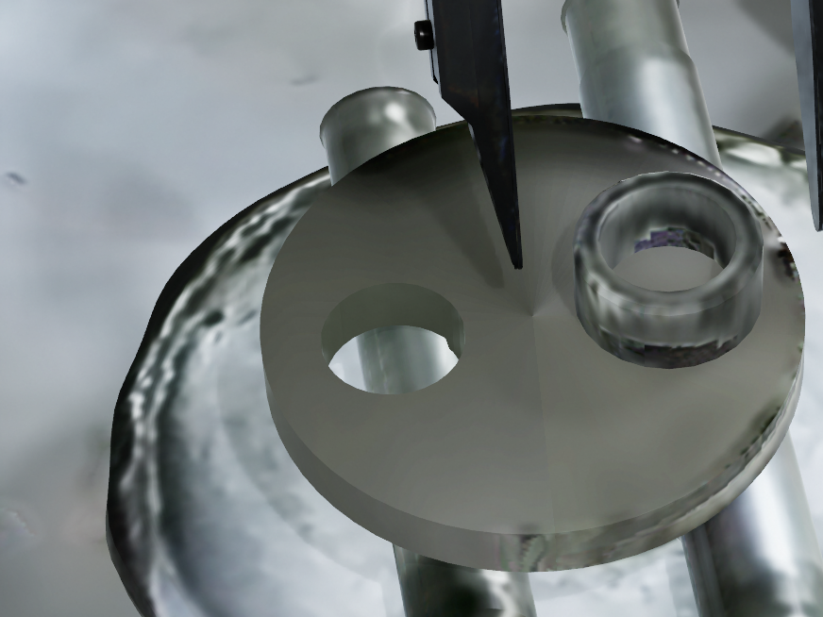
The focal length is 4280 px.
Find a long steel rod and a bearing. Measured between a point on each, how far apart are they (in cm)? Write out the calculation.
Long steel rod: pixel (778, 577), depth ≈ 74.9 cm
Bearing: pixel (693, 320), depth ≈ 75.1 cm
Offset across the image ≈ 4.7 cm
Depth offset = 75.1 - 74.9 = 0.2 cm
Total distance = sqrt(offset across the image^2 + depth offset^2) = sqrt(4.7^2 + 0.2^2) = 4.7 cm
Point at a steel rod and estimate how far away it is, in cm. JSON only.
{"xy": [445, 607], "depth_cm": 74.7}
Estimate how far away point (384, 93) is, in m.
0.82
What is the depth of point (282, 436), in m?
0.76
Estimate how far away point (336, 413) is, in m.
0.76
